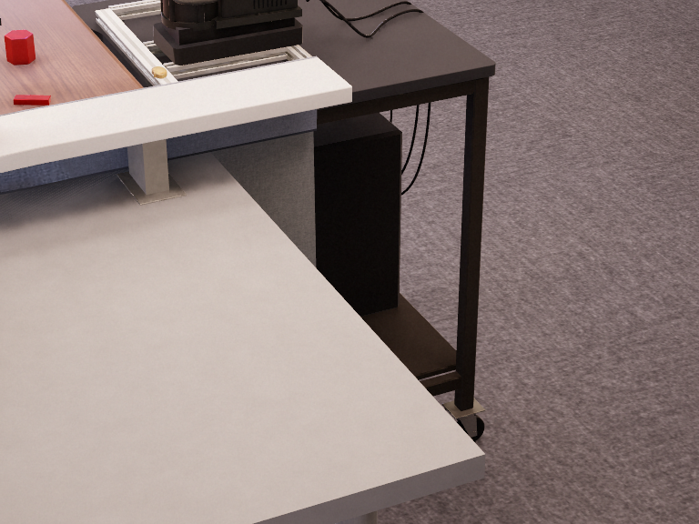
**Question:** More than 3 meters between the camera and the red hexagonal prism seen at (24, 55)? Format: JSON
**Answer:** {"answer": false}

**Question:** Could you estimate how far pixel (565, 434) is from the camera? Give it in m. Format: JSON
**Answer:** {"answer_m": 2.67}

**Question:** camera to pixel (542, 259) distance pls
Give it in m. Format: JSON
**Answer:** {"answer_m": 3.19}

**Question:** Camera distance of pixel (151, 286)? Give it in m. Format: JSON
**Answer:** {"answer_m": 1.72}

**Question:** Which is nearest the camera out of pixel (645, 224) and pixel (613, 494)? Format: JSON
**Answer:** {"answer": "pixel (613, 494)"}

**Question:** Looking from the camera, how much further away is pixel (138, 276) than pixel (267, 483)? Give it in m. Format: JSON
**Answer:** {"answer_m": 0.32}

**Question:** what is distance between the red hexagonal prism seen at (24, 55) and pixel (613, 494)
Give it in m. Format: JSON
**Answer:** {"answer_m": 1.16}

